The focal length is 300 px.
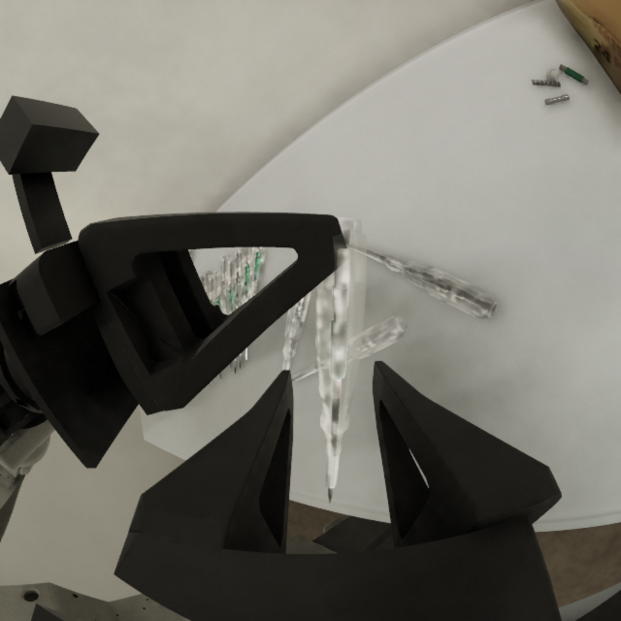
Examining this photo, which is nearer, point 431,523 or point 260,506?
point 431,523

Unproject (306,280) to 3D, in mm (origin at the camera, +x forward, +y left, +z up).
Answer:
(92, 1, 9)

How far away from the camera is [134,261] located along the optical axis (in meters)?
0.078

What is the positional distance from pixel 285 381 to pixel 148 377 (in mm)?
45

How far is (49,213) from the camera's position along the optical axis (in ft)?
0.300

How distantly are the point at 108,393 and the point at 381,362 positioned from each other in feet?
0.333

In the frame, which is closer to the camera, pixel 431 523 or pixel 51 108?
pixel 431 523

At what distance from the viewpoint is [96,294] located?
3.01 inches

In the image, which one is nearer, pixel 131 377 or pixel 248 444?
pixel 248 444

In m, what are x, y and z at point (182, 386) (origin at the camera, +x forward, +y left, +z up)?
(0.090, 0.041, -0.025)

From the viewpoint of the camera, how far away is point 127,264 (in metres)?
0.076

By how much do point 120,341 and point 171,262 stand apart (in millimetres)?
38

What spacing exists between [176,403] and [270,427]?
3.9 cm

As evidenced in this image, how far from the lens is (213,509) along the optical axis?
41 mm

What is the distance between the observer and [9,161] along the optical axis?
0.205 ft

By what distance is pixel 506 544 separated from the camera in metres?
0.030

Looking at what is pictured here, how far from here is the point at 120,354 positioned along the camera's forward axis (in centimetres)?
8.4

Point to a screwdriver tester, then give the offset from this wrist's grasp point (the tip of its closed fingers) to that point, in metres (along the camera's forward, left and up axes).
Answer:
(341, 373), offset (-0.009, -0.002, 0.004)

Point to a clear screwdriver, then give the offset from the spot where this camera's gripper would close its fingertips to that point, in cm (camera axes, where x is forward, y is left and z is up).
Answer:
(481, 300), offset (4.8, -9.4, 3.2)
